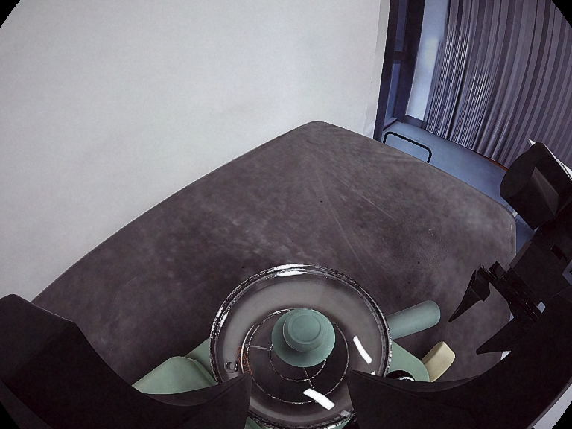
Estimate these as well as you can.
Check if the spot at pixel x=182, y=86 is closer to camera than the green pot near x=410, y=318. no
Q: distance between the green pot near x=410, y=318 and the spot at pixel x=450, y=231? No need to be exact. The distance is about 14 inches.
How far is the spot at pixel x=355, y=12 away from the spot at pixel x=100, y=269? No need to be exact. Estimated: 46 inches.
